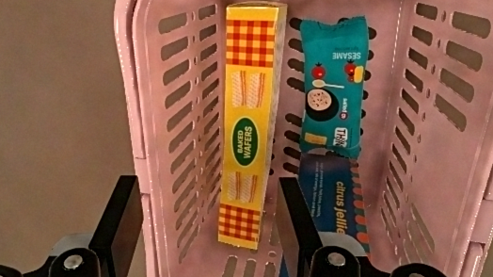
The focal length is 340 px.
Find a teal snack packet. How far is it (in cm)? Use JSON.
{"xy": [341, 122], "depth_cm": 28.6}
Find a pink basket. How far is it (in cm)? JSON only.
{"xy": [471, 194], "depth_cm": 17.1}
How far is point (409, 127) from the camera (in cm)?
31.2
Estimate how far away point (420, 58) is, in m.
0.290
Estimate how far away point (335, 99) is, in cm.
27.8
